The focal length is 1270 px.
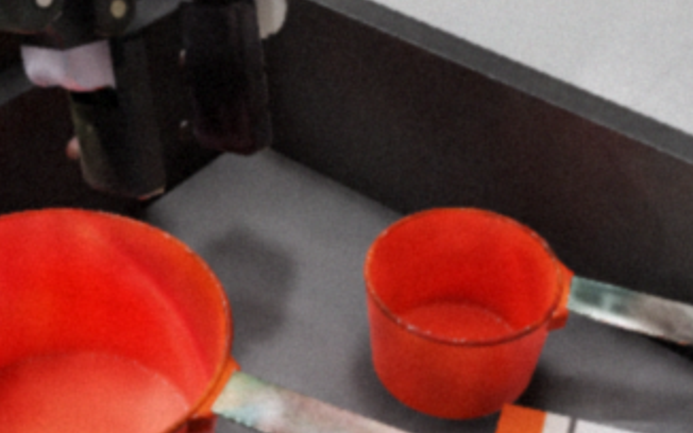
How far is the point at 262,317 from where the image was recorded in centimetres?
39.9

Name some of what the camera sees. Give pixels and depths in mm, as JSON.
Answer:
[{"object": "small red measuring cup", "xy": [460, 353], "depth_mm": 342}]

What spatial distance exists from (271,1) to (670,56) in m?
1.62

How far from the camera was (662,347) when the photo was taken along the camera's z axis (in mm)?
394

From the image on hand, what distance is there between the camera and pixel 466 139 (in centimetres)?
40.2

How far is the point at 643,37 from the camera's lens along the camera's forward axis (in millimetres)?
1881

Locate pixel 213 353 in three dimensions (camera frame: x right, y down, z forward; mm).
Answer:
(-35, 37, 339)

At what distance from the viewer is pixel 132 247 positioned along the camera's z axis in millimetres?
356

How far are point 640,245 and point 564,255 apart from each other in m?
0.03

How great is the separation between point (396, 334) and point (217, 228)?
104mm

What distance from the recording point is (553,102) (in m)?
0.37

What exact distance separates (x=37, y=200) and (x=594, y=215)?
170 mm

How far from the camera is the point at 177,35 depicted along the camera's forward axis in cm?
41.2

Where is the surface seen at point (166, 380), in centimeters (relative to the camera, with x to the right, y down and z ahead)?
(-5.2, 4.8, 37.1)

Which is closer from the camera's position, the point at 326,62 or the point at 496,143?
the point at 496,143

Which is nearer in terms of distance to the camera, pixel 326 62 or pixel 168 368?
pixel 168 368

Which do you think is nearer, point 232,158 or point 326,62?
point 326,62

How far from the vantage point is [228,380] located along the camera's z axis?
0.31 metres
